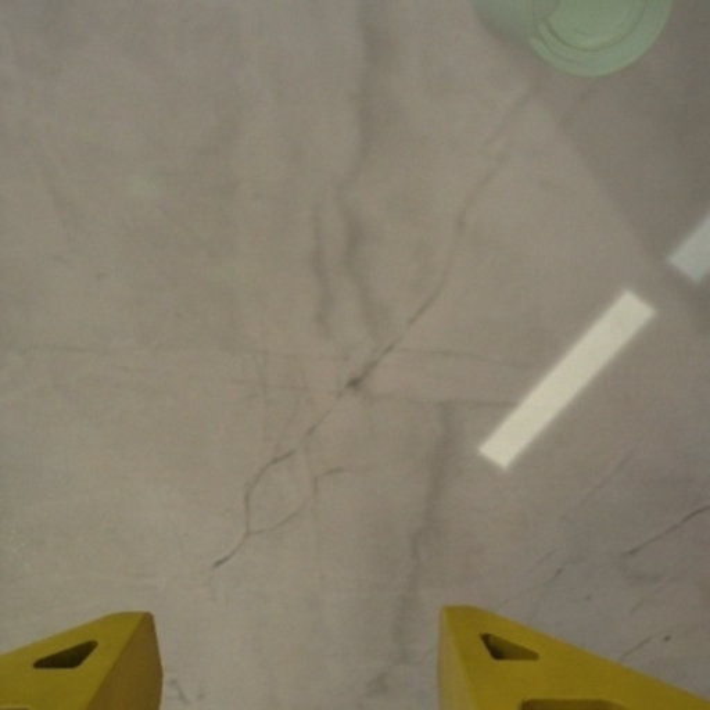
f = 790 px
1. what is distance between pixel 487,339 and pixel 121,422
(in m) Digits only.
0.069
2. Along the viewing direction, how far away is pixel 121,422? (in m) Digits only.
0.147
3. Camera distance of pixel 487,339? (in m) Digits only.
0.138
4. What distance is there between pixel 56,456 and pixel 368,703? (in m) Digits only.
0.090
